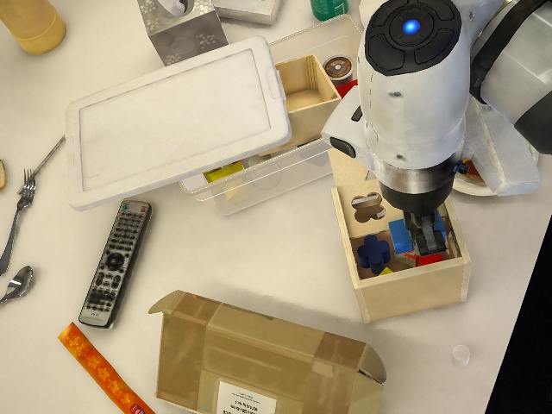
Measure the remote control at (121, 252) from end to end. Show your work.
Physical size ≈ 20.4 cm
Edge pixels: (93, 327), (141, 201)
Apparent size = √((141 − 93)² + (327 − 201)²) = 135 px
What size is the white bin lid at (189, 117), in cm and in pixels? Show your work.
Physical size ≈ 33.6 cm
Edge pixels: (66, 160), (282, 85)
Apparent size = √((282 − 66)² + (160 − 85)²) = 229 px
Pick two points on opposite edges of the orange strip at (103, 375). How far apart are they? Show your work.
Physical size ≈ 3.0 cm
Edge pixels: (97, 382), (113, 367)
Apparent size = √((113 − 97)² + (382 − 367)²) = 22 px
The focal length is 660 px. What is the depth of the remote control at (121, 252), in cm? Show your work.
Distance = focal length × physical size / apparent size = 660 × 20.4 / 135 = 99.7 cm
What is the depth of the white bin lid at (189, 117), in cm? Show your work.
Distance = focal length × physical size / apparent size = 660 × 33.6 / 229 = 96.8 cm
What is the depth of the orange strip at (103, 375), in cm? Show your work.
Distance = focal length × physical size / apparent size = 660 × 3.0 / 22 = 90.0 cm
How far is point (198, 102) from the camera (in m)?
0.960
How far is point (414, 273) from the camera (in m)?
0.761
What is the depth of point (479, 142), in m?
0.612
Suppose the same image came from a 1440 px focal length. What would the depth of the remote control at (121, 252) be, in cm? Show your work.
Distance = focal length × physical size / apparent size = 1440 × 20.4 / 135 = 217.6 cm
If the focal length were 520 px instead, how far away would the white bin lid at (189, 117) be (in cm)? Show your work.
Distance = focal length × physical size / apparent size = 520 × 33.6 / 229 = 76.3 cm
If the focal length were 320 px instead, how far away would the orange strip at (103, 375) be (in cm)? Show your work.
Distance = focal length × physical size / apparent size = 320 × 3.0 / 22 = 43.6 cm
